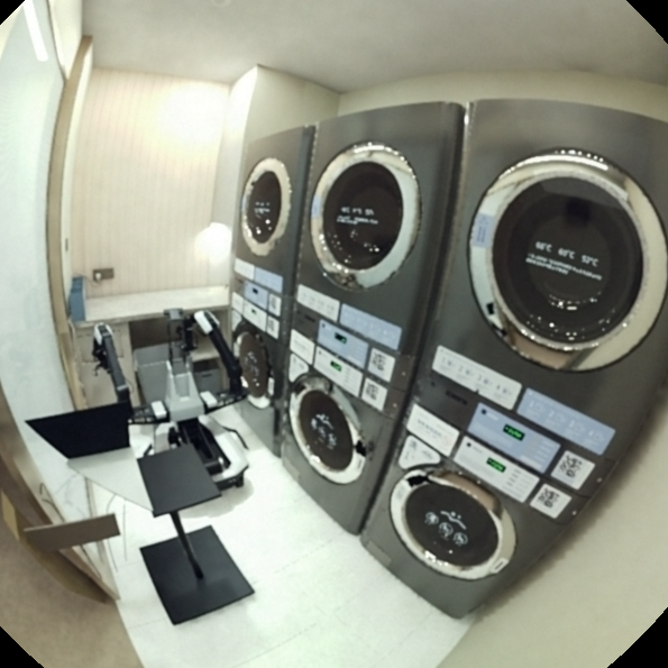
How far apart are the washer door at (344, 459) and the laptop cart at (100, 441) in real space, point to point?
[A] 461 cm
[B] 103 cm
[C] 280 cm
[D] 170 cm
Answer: [B] 103 cm
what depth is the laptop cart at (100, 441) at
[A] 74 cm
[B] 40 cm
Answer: [A] 74 cm
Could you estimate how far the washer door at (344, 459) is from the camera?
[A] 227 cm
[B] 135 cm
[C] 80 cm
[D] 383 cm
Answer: [B] 135 cm
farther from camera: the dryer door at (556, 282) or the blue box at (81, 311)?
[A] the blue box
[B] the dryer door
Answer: [A] the blue box
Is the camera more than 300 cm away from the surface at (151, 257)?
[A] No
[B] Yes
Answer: [A] No
